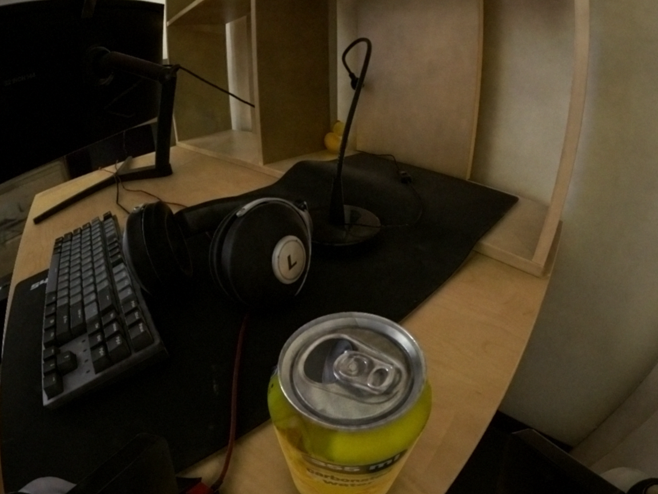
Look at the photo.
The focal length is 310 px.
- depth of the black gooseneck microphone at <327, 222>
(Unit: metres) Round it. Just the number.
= 0.42
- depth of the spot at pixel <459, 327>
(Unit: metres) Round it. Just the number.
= 0.28
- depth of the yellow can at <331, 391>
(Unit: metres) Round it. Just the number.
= 0.10
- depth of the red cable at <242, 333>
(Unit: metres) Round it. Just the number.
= 0.27
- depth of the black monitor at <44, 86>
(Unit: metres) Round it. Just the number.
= 0.44
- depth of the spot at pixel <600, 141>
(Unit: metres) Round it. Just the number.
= 0.40
